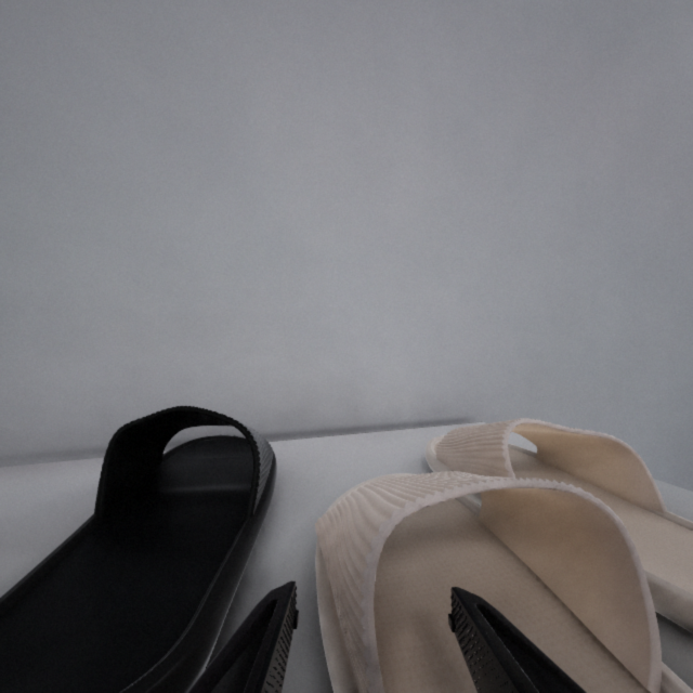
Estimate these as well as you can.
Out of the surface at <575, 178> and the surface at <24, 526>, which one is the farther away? surface at <575, 178>
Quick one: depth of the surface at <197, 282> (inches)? 13.6
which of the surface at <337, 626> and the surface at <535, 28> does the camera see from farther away surface at <535, 28>
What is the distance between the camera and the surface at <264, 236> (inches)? 14.3
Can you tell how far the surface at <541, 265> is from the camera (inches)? 18.9
